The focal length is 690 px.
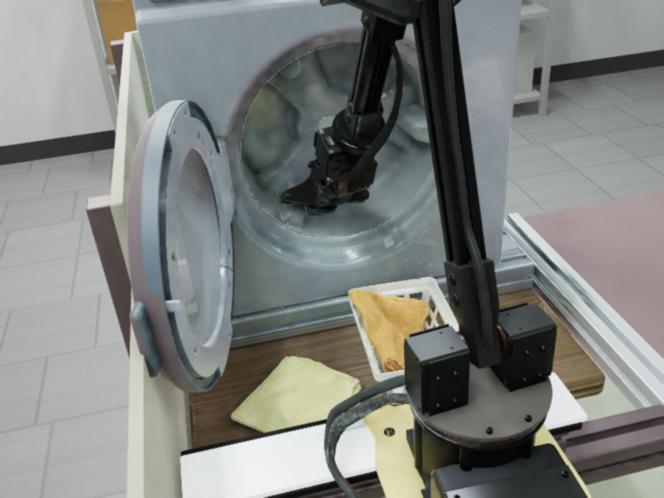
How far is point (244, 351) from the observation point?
2.649ft

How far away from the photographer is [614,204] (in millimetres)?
1297

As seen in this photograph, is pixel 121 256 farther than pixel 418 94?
No

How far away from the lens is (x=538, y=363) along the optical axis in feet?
1.52

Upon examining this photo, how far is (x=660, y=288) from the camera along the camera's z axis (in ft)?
3.51

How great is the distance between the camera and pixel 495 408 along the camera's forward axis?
1.503 ft

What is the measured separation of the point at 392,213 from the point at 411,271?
73 millimetres

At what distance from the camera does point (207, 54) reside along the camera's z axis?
2.109 feet

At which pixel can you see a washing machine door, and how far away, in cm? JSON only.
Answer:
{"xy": [169, 278], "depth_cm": 49.0}

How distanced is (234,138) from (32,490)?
4.639 ft

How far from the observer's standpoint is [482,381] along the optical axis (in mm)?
480

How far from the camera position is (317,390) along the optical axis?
2.412 ft

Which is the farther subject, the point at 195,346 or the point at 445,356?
the point at 195,346

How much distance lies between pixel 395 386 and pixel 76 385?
1.76m

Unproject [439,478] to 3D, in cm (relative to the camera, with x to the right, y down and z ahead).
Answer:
(7.2, 15.3, 45.9)

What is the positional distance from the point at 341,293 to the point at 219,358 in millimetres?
228

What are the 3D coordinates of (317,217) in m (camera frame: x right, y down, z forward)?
(-0.018, -0.039, 0.855)

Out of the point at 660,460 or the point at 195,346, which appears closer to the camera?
the point at 195,346
